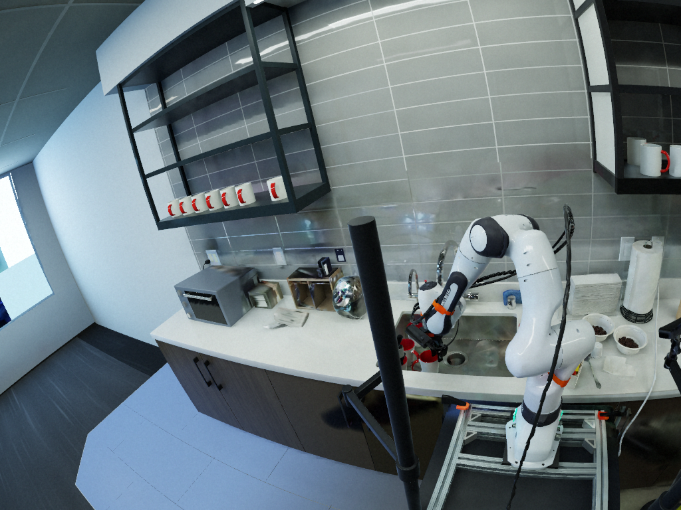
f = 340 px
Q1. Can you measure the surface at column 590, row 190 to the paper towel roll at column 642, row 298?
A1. Roughly 0.51 meters.

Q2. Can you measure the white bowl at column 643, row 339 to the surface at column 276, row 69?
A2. Roughly 1.87 meters.

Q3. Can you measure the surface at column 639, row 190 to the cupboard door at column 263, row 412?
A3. Roughly 2.03 meters.

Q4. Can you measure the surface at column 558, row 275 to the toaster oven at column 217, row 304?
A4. Roughly 1.65 meters.

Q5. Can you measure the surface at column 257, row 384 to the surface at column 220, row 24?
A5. Roughly 1.75 meters.

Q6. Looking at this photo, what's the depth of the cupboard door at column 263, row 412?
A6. 1.75 meters, roughly.

